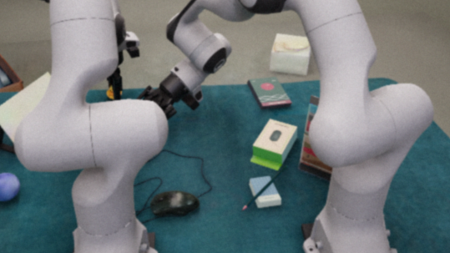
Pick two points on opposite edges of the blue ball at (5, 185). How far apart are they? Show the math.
True size ≈ 6.5 cm
Endpoints: (5, 173), (5, 201)
Apparent size = 201 - 173 = 28 px
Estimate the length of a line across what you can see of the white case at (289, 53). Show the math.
True size ≈ 24.0 cm
Endpoints: (271, 51), (309, 56)
Apparent size = √((309 - 271)² + (56 - 51)²) = 38 px
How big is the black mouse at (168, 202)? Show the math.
True size ≈ 11.5 cm
Endpoints: (150, 204), (199, 201)
Apparent size = √((199 - 150)² + (204 - 201)²) = 49 px
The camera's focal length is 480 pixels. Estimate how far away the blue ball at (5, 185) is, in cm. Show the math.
Distance = focal length × true size / apparent size = 480 × 6.5 / 28 = 111.4 cm
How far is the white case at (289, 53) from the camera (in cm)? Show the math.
Distance = focal length × true size / apparent size = 480 × 24.0 / 38 = 303.2 cm
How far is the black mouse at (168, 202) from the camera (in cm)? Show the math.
Distance = focal length × true size / apparent size = 480 × 11.5 / 49 = 112.7 cm
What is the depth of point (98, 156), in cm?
79.4
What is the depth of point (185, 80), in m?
1.335
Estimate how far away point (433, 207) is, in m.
1.157
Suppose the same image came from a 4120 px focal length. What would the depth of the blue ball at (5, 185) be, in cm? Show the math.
Distance = focal length × true size / apparent size = 4120 × 6.5 / 28 = 956.4 cm
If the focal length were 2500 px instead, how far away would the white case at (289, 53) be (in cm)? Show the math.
Distance = focal length × true size / apparent size = 2500 × 24.0 / 38 = 1578.9 cm
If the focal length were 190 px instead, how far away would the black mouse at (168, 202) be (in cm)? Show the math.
Distance = focal length × true size / apparent size = 190 × 11.5 / 49 = 44.6 cm
